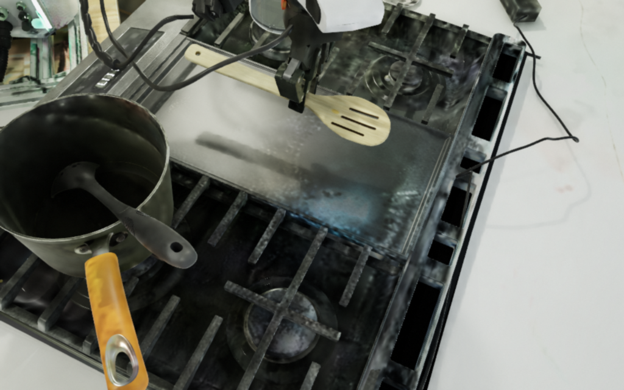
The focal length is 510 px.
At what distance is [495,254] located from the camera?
0.70m

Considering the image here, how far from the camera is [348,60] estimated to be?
913 millimetres

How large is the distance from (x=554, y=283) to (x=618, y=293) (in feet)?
0.28

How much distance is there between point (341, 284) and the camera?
2.215 feet

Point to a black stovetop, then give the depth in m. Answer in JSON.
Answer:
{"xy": [292, 315], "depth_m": 0.594}

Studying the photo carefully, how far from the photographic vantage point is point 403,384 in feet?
1.84

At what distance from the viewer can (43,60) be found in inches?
41.33

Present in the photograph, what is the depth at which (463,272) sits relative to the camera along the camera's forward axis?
0.68 m

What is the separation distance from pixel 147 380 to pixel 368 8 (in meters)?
0.37

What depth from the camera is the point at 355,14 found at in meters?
0.48

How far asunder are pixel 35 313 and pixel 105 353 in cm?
27.3

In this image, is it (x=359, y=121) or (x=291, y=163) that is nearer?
(x=359, y=121)

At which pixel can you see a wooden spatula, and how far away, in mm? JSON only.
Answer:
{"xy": [325, 106], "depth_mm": 676}

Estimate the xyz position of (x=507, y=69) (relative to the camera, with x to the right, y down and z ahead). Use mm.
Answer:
(337, -215, 883)

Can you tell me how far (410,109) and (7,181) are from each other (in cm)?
59.2

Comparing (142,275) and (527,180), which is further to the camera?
(527,180)

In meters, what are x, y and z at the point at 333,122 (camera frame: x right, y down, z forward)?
(0.028, -0.094, 0.667)

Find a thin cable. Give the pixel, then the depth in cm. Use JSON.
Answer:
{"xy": [467, 171], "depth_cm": 70.0}

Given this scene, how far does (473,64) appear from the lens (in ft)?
2.99

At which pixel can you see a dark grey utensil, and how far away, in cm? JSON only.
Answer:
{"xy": [151, 230], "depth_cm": 42.5}

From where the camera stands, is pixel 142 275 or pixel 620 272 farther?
pixel 620 272
